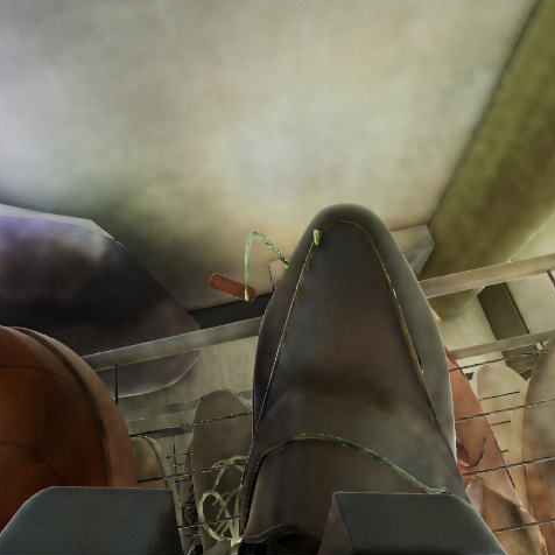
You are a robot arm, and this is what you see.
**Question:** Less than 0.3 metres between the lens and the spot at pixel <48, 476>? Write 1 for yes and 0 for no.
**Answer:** 1

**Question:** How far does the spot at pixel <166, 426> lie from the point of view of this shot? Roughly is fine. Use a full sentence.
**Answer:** The spot at pixel <166, 426> is at a depth of 71 centimetres.

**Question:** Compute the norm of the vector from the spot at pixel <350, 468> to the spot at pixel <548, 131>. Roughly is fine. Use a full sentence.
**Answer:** The distance from the spot at pixel <350, 468> to the spot at pixel <548, 131> is 42 centimetres.

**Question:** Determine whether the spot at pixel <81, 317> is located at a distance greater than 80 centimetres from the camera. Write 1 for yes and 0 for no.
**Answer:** 0

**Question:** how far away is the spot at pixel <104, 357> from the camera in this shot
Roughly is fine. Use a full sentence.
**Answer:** Looking through the camera, the spot at pixel <104, 357> is about 24 centimetres away.

